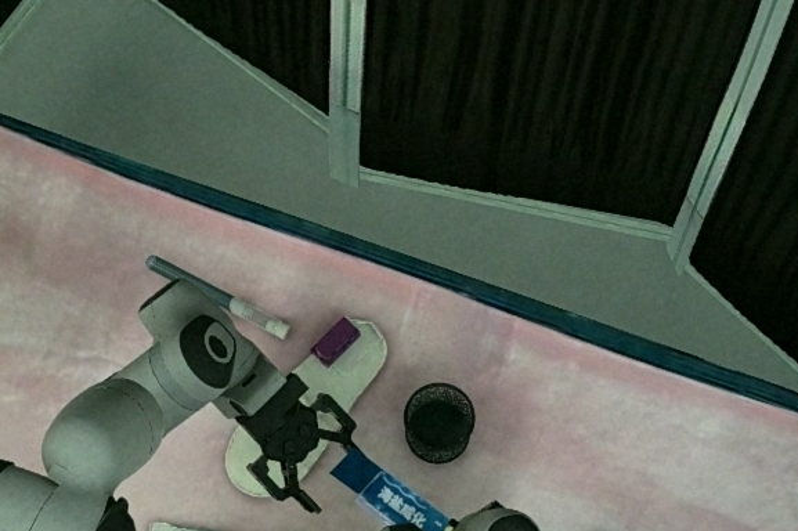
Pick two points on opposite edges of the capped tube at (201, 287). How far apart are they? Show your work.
True size: about 19.2 cm
Edge pixels: (146, 259), (277, 327)
Apparent size = sqrt((277 - 146)^2 + (327 - 259)^2) = 148 px
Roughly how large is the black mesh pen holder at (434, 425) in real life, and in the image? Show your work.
True size: about 9.0 cm
Edge pixels: (403, 423), (474, 423)
Apparent size = 474 - 403 = 71 px
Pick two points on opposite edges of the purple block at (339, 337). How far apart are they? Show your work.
True size: about 6.4 cm
Edge pixels: (318, 359), (352, 325)
Apparent size = sqrt((352 - 318)^2 + (359 - 325)^2) = 48 px
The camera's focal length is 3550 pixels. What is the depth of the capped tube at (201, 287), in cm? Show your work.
Distance = focal length * true size / apparent size = 3550 * 19.2 / 148 = 460.5 cm
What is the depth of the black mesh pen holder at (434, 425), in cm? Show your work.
Distance = focal length * true size / apparent size = 3550 * 9.0 / 71 = 450.0 cm
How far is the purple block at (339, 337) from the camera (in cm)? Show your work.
Distance = focal length * true size / apparent size = 3550 * 6.4 / 48 = 473.3 cm
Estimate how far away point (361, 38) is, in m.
4.637
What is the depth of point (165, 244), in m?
4.632
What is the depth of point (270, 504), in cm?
457.1
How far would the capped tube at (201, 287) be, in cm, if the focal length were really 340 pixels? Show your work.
Distance = focal length * true size / apparent size = 340 * 19.2 / 148 = 44.1 cm
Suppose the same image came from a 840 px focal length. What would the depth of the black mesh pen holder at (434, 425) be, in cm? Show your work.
Distance = focal length * true size / apparent size = 840 * 9.0 / 71 = 106.5 cm
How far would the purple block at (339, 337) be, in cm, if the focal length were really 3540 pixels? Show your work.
Distance = focal length * true size / apparent size = 3540 * 6.4 / 48 = 472.0 cm
